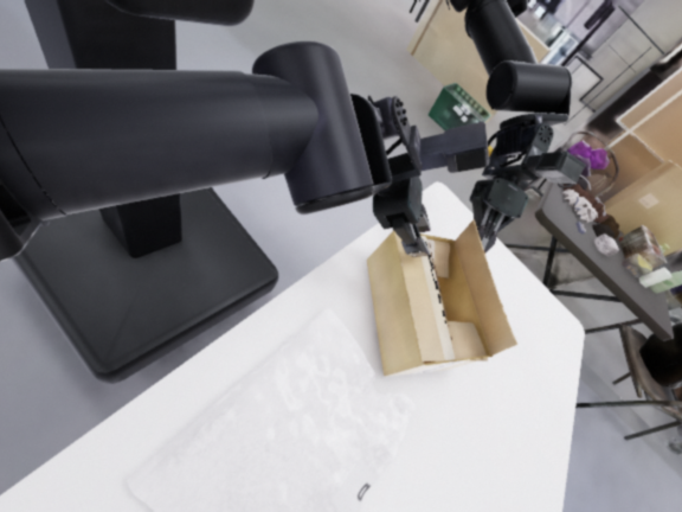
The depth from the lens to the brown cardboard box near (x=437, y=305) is 45 cm.
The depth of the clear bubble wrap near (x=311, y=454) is 37 cm.
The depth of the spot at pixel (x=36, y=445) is 89 cm.
